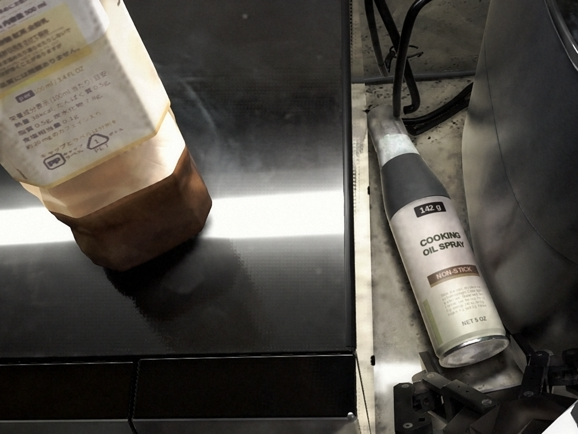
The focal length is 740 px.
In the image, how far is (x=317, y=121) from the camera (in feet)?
1.13

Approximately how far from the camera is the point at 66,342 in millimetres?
310

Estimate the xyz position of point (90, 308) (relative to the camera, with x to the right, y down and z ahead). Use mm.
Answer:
(-84, 39, 315)

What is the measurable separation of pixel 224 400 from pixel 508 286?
0.29 meters

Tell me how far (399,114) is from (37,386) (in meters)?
0.40

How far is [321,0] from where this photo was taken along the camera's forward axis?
14.90 inches

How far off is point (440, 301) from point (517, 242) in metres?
0.09

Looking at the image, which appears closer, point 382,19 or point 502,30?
point 502,30

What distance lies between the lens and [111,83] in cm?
22.3

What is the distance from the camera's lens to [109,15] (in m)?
0.21

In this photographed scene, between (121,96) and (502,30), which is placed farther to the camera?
(502,30)

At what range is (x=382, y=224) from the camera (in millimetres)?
627

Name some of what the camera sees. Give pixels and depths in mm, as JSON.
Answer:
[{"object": "cords", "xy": [454, 100], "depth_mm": 668}]

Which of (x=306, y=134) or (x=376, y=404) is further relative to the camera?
(x=376, y=404)

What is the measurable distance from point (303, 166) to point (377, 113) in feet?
1.02

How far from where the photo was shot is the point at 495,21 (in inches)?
18.03

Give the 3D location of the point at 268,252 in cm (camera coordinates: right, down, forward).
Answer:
(-0.9, 1.5, 31.6)

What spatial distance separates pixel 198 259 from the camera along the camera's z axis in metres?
0.32
